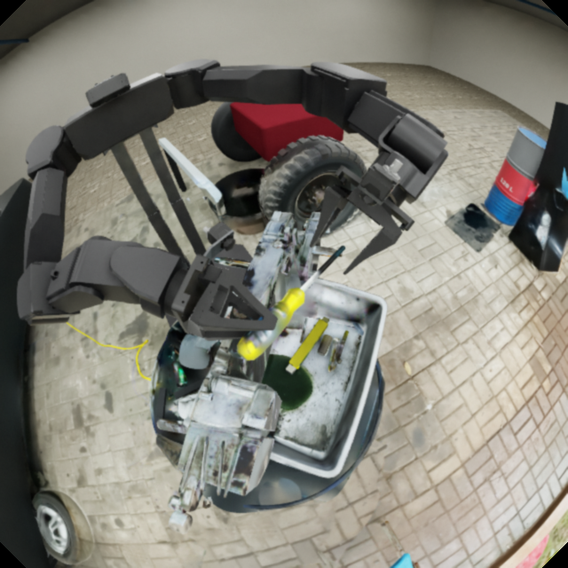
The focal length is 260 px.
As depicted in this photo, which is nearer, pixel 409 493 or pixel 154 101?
pixel 154 101

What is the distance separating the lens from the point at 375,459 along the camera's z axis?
1.089 m

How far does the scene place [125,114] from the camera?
0.444 m

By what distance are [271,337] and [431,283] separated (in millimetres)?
1684

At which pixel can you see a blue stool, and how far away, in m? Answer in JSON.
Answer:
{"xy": [406, 556], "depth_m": 0.528}

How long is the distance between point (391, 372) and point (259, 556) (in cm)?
126.3

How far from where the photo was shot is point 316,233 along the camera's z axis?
308 mm

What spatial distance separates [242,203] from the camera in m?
2.168

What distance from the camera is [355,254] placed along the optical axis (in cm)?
179.7

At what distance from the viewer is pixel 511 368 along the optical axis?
47.45 inches

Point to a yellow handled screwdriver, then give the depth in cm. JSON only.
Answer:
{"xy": [254, 346], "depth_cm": 26.9}

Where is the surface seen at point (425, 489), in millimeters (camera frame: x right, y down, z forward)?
(740, 1074, 945)

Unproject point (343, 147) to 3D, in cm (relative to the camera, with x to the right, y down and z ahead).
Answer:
(34.2, -77.7, 134.6)

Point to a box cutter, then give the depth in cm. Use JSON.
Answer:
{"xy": [319, 330], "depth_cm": 61.4}

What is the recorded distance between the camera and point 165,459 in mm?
1149

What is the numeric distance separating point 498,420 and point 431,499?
0.612 metres

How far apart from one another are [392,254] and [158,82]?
1729mm

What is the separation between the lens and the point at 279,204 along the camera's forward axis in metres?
1.437

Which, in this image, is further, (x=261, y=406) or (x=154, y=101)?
(x=154, y=101)

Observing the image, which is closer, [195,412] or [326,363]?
[195,412]
